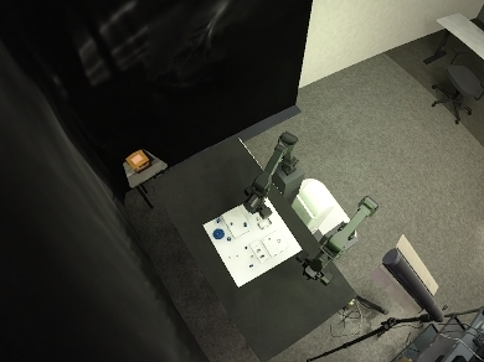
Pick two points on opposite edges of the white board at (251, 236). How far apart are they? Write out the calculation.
Real size ≈ 38.4 cm
Endpoints: (234, 207), (270, 269)
Size in the image = √((270 − 234)² + (269 − 207)²) = 72 px
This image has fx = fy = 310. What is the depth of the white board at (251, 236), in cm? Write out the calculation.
Depth = focal length × real size / size in the image = 310 × 38.4 / 72 = 165.3 cm
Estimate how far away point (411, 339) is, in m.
2.076
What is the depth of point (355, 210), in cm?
260.4
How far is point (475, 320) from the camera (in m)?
1.363
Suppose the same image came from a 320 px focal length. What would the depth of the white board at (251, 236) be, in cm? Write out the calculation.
Depth = focal length × real size / size in the image = 320 × 38.4 / 72 = 170.7 cm
